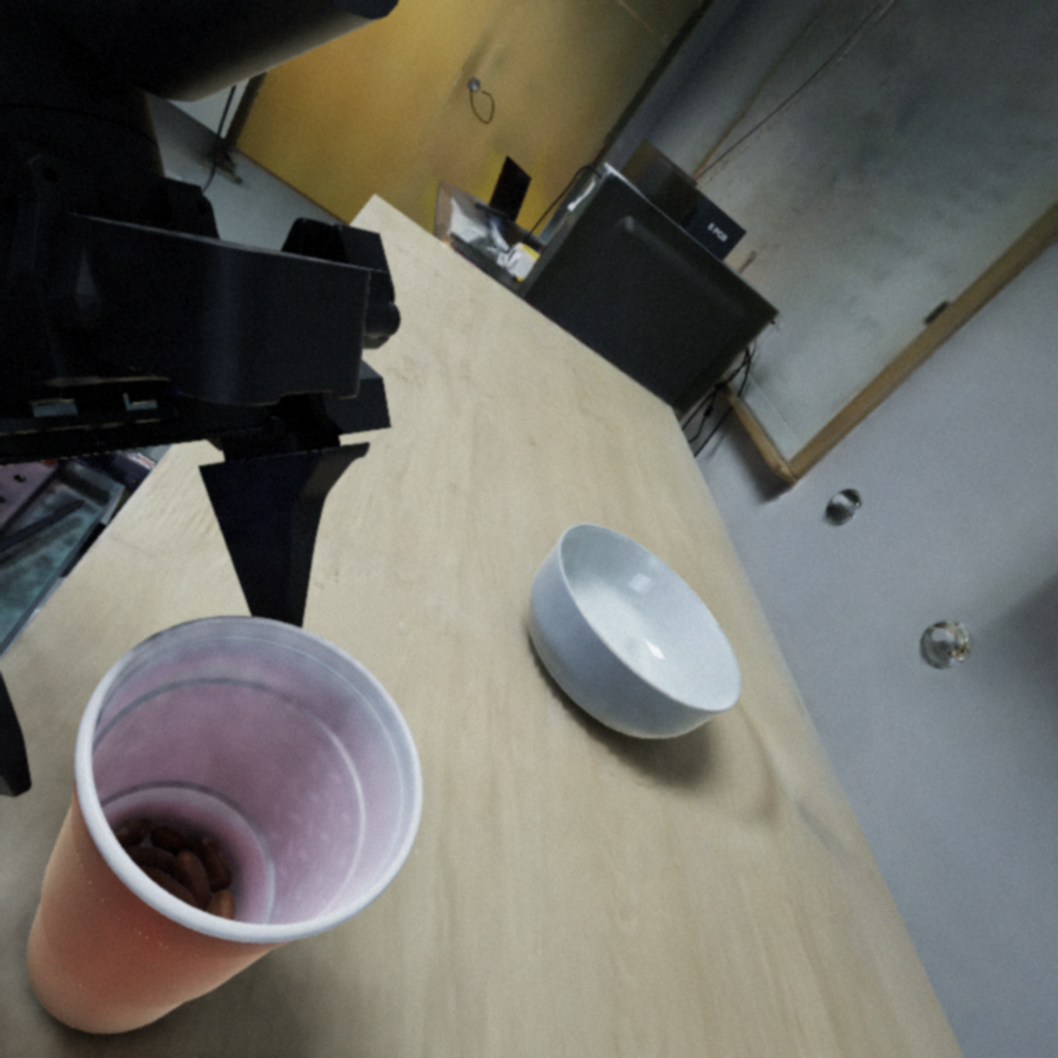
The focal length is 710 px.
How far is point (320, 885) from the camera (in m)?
0.227
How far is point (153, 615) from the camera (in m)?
0.351
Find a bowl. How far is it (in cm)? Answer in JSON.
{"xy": [660, 661], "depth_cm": 60.4}
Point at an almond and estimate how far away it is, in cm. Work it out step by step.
Pixel: (212, 864)
Edge pixels: (202, 837), (224, 889)
Span in pixels = sqrt((224 - 202)^2 + (889 - 837)^2) = 56 px
Actual span ≈ 2.0 cm
Depth = focal length * actual span / span in pixels = 710 * 2.0 / 56 = 25.4 cm
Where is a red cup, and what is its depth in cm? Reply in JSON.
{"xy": [305, 802], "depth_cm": 25.1}
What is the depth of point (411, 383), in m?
0.723
